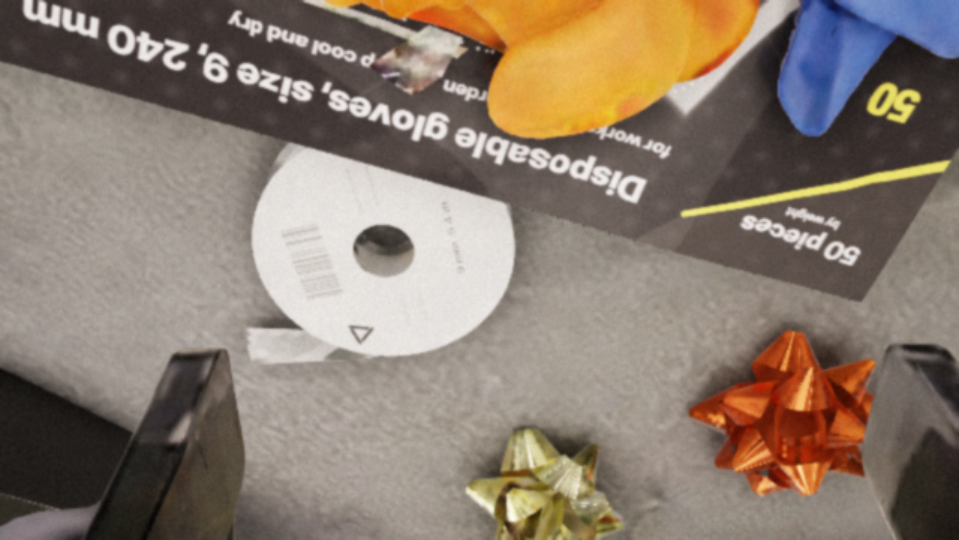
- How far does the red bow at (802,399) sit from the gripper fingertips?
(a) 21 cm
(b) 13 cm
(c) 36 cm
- a
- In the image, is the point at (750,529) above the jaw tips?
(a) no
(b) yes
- a
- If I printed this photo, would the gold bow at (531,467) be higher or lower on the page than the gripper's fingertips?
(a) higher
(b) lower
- b
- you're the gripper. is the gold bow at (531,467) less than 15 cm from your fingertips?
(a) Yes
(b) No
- b
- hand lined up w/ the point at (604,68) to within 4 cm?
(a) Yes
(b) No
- a
